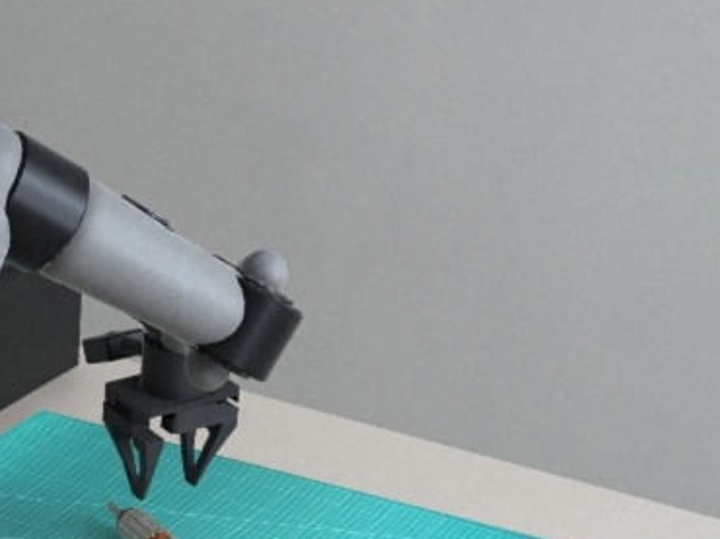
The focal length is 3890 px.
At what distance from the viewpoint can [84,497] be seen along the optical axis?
3.59 m

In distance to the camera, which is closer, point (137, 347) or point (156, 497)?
point (137, 347)

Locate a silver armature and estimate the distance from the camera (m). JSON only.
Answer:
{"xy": [133, 524], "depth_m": 3.472}

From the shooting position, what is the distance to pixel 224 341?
2934mm

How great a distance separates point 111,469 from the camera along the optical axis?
364.9 cm

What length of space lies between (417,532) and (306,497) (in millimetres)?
121

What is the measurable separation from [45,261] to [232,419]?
551 mm

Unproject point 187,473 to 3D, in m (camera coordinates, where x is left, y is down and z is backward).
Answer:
(0.150, 0.178, -3.390)

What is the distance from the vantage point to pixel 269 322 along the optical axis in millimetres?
2940

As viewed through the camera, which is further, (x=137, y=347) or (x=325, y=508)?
(x=325, y=508)

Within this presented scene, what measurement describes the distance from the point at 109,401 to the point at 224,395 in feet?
0.32

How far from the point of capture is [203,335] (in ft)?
9.60

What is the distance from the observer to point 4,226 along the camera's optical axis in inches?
110.03

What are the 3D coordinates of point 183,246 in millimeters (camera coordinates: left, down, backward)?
(131, -17, -2898)

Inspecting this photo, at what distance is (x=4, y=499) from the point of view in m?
3.57

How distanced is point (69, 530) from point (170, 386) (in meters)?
0.27

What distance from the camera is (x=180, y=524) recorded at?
139.45 inches
